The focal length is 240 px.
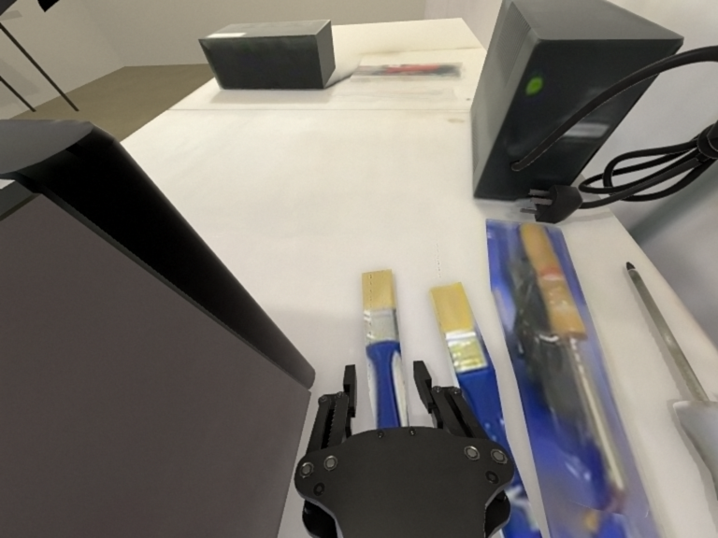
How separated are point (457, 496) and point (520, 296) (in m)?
0.17

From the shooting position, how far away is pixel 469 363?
171mm

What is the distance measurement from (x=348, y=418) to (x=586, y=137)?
0.981ft

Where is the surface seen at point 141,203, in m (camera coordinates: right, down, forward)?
(-0.042, -0.013, 0.045)

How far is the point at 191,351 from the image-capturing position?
0.06 metres

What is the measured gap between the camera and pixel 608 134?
20.3 cm

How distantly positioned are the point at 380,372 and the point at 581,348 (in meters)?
0.14

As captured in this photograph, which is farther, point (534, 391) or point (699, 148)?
point (699, 148)

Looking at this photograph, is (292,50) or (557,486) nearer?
(557,486)

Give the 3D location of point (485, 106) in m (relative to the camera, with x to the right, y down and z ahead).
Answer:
(0.165, -0.213, 0.307)

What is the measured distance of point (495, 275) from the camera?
221mm

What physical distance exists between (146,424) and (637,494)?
21.6cm

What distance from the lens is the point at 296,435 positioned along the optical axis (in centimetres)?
14.8

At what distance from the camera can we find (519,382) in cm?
16.7

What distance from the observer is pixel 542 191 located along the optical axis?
0.806 ft

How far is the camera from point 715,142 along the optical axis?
0.18 meters

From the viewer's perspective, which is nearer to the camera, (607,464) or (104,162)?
(104,162)
